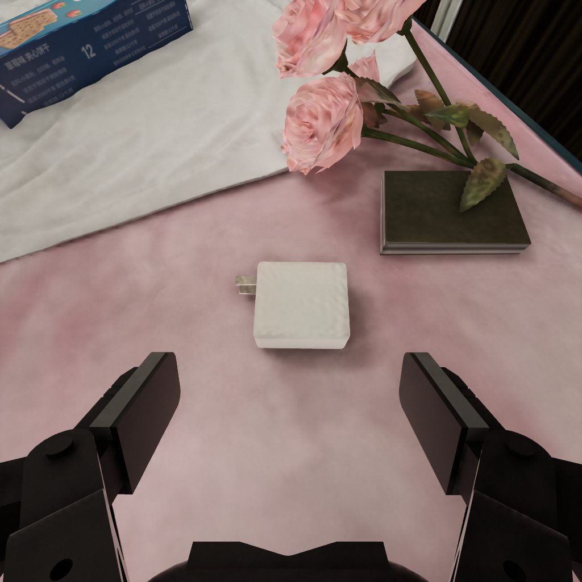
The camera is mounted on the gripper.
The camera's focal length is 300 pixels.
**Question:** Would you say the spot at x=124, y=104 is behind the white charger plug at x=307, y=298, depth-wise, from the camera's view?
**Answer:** yes

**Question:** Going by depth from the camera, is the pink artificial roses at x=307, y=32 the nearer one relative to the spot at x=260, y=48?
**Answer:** yes

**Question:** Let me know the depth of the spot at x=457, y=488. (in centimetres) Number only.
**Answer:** 7.8

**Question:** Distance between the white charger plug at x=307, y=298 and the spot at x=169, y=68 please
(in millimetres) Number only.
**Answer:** 290

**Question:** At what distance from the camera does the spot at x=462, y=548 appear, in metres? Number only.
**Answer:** 0.042

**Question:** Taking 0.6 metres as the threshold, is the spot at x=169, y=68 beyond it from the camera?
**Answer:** no

